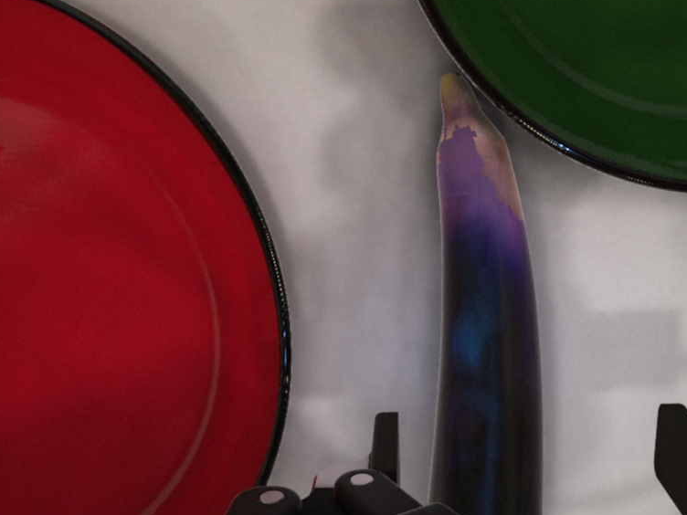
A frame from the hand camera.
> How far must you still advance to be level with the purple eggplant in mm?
40
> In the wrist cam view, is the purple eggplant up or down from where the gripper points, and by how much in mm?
up by 17
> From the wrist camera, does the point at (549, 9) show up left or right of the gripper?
right
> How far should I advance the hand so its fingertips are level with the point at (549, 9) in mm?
86
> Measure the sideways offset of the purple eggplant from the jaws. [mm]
left by 10
